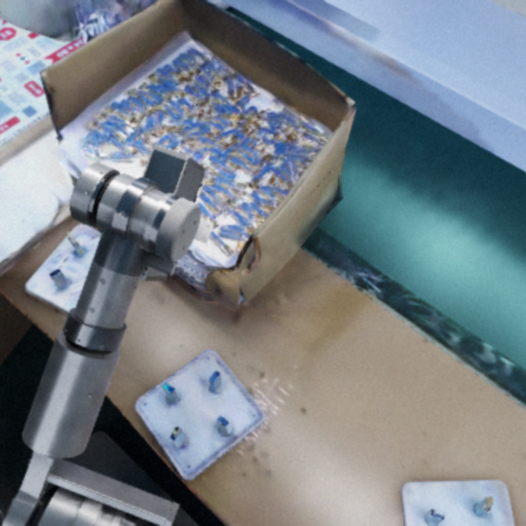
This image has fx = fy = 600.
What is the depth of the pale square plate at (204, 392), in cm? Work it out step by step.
Actual size ~ 14.6 cm
Edge pixels: (159, 443), (240, 382)
Apparent size = sqrt((240 - 159)**2 + (443 - 382)**2) = 101 px
Distance = focal length * actual size / apparent size = 600 * 14.6 / 101 = 86.7 cm
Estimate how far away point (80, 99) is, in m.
0.980
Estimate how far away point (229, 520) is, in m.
0.827
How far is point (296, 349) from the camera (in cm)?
95.6
